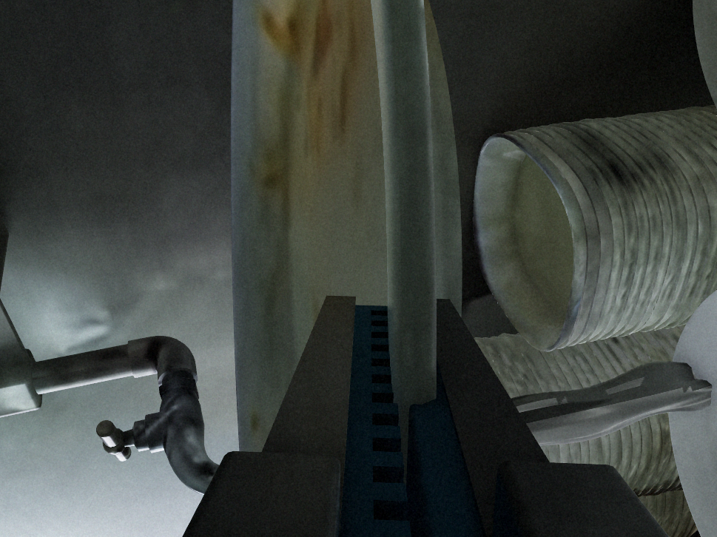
Q1. gripper pushed 50cm where it points... still short of the metal tap @ [184, 416]? Answer in JSON.
A1. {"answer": false}

Q2. Would a move to the left bring the gripper in line with the metal tap handle? Answer in JSON.
A2. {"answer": true}

Q3. Does the metal tap @ [184, 416] appear on the right-hand side relative to the gripper? Answer in JSON.
A3. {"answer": false}

Q4. The metal tap handle: how far in front of the fingers, along the direction the hand points, in centimetres? Answer in JSON.
A4. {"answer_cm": 28.5}

Q5. up or down in the cam view to aim at the metal tap @ [184, 416]
Answer in JSON.
A5. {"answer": "down"}

